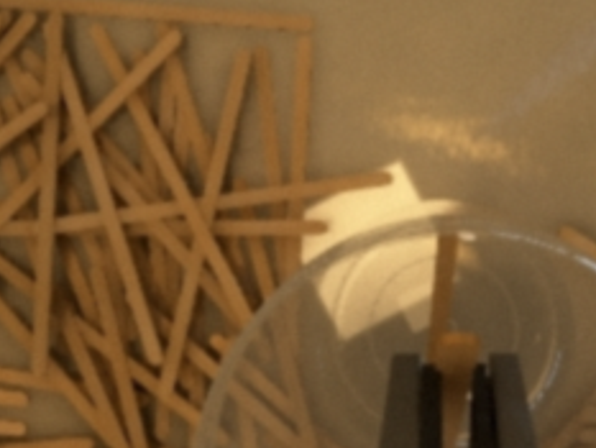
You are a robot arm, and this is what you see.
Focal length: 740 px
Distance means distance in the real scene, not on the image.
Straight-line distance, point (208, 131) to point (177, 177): 2 cm.
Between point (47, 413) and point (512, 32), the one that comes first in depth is point (512, 32).
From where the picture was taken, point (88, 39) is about 31 cm away.
